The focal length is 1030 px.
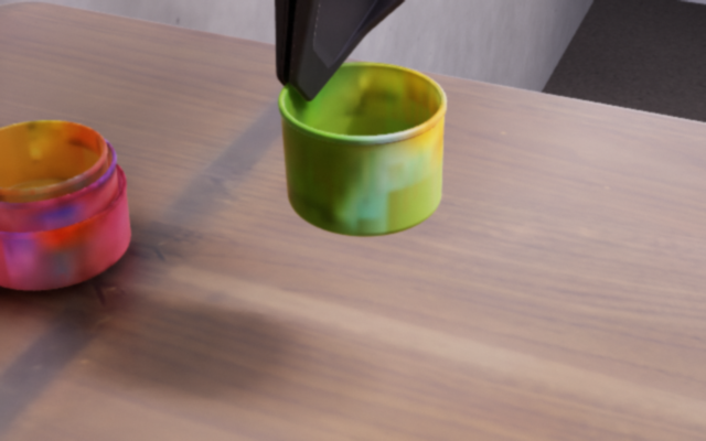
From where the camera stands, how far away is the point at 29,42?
1.950ft

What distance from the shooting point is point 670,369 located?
0.365m

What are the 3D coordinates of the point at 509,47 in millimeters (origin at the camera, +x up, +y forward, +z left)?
(348, 2077, -314)

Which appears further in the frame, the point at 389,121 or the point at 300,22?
the point at 389,121

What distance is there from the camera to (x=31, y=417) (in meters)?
0.340

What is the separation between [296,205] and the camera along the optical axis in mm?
315

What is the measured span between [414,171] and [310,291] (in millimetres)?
114

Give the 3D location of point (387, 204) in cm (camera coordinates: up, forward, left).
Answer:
(0.5, 30.1, -1.0)

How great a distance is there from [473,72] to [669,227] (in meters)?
1.425

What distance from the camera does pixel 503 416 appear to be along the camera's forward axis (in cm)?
34.4

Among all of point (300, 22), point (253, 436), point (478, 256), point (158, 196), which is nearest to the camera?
point (300, 22)

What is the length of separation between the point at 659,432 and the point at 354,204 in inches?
5.13

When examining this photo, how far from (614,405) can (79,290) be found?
203 millimetres

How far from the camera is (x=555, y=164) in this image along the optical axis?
0.486m

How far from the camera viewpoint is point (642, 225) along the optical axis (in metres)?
0.443

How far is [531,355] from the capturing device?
0.370 metres

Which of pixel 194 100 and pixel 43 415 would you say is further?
pixel 194 100
